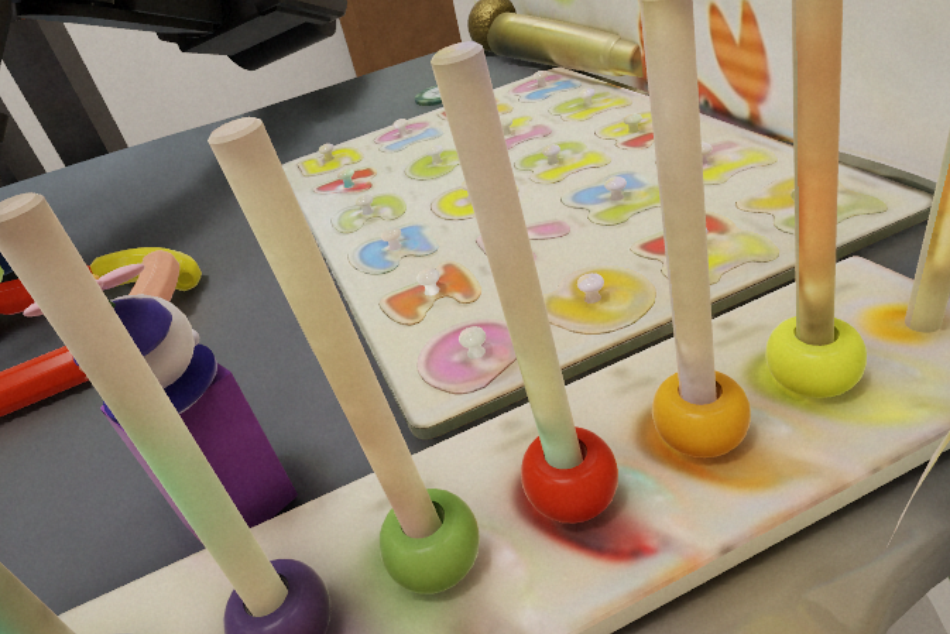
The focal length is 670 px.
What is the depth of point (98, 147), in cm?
68.6
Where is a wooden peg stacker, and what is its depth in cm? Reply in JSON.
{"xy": [688, 507], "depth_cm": 18.0}
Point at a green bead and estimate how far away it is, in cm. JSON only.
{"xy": [448, 544], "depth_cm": 16.9}
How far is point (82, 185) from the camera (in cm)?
56.6
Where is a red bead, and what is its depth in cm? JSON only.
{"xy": [565, 497], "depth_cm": 17.5}
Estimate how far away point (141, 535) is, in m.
0.231
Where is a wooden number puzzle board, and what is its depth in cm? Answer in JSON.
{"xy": [395, 342], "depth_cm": 27.7}
